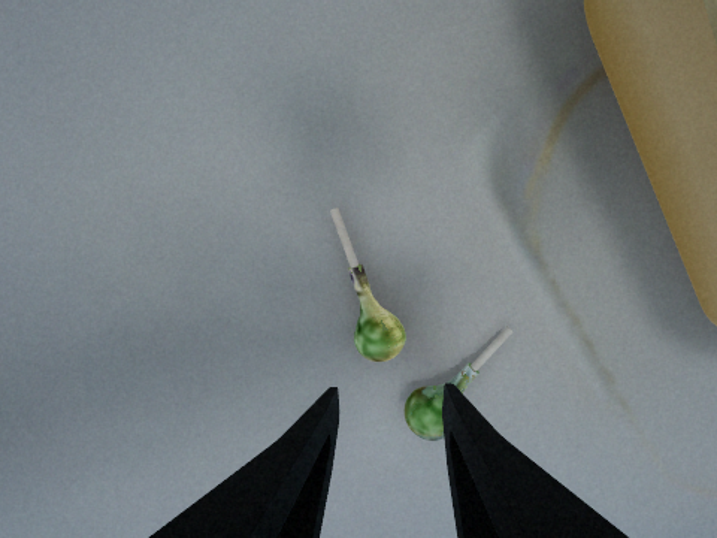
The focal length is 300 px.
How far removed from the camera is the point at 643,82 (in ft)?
0.281

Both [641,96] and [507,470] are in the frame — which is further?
[641,96]

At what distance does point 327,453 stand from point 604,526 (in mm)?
73

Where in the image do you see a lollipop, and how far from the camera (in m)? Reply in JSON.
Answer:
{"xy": [374, 338], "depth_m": 0.147}

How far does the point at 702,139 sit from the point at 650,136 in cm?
2.8

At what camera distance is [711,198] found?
0.080 meters

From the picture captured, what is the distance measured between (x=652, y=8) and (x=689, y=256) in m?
0.104

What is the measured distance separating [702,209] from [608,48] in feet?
0.216

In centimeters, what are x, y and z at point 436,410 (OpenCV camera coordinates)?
(4.7, 7.7, 15.8)

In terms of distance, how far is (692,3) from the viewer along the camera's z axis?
0.057 meters

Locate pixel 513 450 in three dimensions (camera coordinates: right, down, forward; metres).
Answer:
(0.035, 0.039, 0.060)

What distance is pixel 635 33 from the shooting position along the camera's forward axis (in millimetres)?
78

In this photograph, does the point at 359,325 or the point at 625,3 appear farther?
the point at 359,325

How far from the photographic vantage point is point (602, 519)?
1.64 inches

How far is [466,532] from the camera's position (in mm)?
74

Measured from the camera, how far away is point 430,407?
159 mm

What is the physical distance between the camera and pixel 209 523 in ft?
0.173

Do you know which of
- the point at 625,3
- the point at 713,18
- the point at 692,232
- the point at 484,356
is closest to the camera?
the point at 713,18
